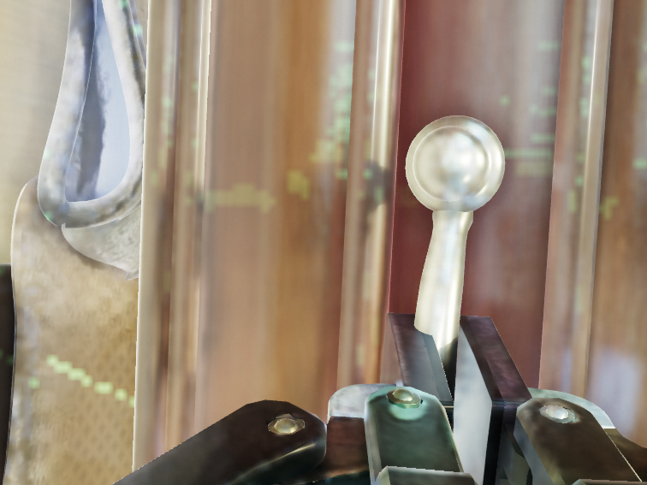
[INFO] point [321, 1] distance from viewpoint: 18.1 cm
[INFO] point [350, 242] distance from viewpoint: 17.9 cm
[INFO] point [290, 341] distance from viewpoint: 18.4 cm
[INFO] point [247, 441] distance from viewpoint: 11.0 cm
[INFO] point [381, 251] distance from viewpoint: 17.9 cm
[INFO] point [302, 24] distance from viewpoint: 18.2 cm
